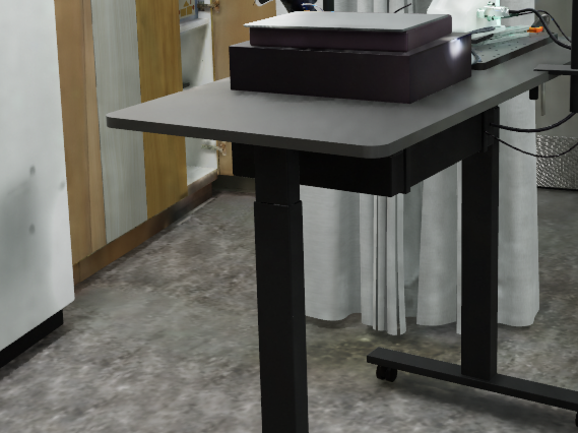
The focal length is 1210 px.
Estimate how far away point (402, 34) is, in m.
2.268
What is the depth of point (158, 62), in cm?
448.3
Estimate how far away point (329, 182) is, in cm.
232.5
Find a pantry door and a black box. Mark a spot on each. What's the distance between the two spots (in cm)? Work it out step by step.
Pantry door: at (156, 12), depth ≈ 444.5 cm
Black box: at (453, 67), depth ≈ 241.6 cm
Offset across the image ≈ 66.5 cm
Depth offset = 444.5 - 241.6 = 202.9 cm
Total distance = √(offset across the image² + depth offset²) = √(66.5² + 202.9²) = 213.5 cm
